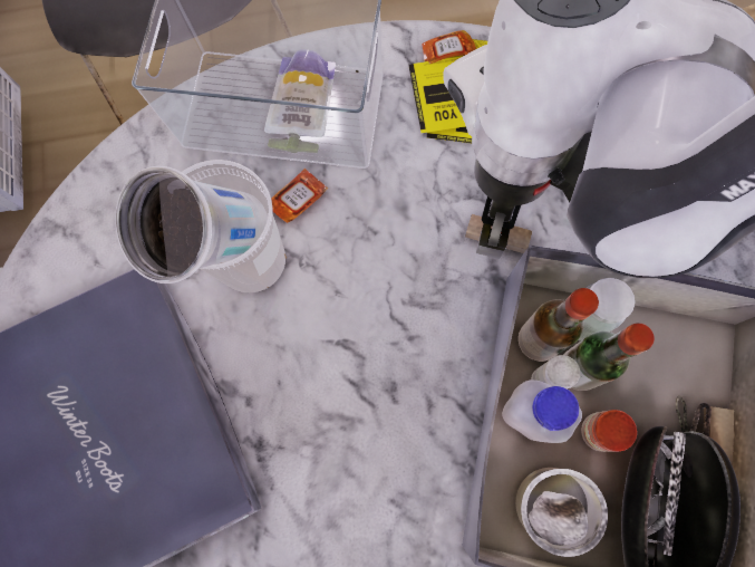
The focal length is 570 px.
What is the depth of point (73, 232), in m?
0.714
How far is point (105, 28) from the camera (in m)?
1.131
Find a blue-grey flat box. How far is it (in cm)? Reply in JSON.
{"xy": [89, 402], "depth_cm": 63.8}
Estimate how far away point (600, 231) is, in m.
0.352
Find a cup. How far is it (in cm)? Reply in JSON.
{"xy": [151, 257], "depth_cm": 52.4}
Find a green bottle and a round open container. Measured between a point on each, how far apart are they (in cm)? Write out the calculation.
Green bottle: at (606, 366), depth ≈ 54.7 cm
Round open container: at (563, 505), depth ≈ 57.9 cm
Offset in the image plane ≈ 14.6 cm
Depth offset = 57.9 - 54.7 = 3.2 cm
Total distance = sqrt(offset in the image plane^2 + depth offset^2) = sqrt(14.6^2 + 3.2^2) = 14.9 cm
